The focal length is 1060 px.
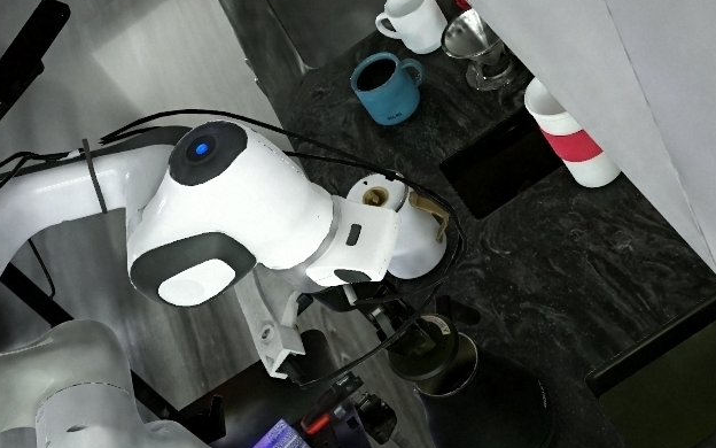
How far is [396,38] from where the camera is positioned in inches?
68.11

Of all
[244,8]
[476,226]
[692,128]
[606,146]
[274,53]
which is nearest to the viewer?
[692,128]

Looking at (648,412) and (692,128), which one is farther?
(648,412)

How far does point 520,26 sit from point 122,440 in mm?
611

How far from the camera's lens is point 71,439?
3.585 feet

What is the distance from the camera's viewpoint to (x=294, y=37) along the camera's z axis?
6.617 ft

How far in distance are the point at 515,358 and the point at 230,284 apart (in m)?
0.496

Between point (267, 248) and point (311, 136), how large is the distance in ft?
2.726

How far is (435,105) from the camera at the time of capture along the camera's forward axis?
162.6 centimetres

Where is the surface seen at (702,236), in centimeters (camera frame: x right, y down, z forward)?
(21.7, 0.8, 66.5)

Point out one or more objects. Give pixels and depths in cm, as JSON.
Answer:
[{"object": "black kettle", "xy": [508, 402], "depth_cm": 115.1}, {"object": "blue mug", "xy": [387, 77], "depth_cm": 165.7}, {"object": "white mug", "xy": [406, 1], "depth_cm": 170.7}]

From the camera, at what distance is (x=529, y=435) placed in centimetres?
116.8

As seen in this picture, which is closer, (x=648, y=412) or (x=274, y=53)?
(x=648, y=412)

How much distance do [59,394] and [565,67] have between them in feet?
2.243

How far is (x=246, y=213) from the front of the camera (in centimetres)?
87.0

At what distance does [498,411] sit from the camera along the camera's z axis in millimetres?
1144

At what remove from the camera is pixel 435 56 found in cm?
169.3

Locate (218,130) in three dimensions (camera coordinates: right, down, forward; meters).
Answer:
(-0.115, -0.077, 0.871)
